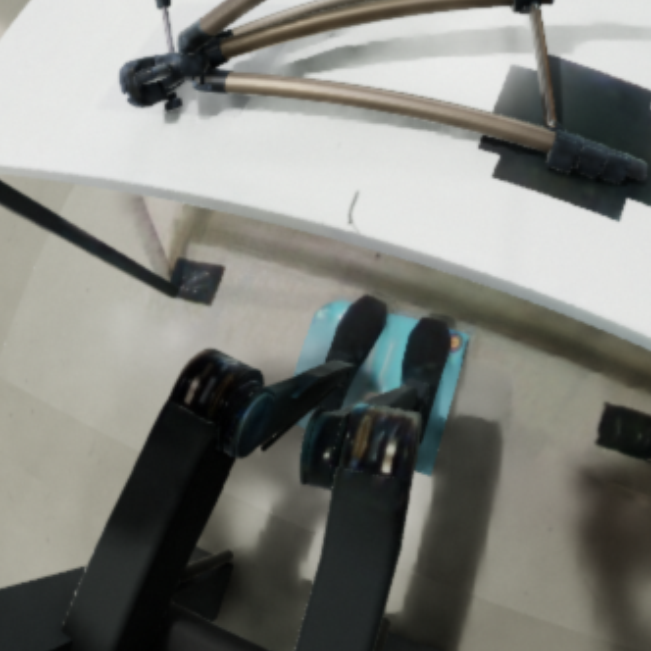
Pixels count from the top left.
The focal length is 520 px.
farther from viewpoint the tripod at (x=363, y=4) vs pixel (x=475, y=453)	pixel (x=475, y=453)
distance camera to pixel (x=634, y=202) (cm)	35.1
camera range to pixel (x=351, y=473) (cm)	52.8
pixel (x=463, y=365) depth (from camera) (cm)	107.3
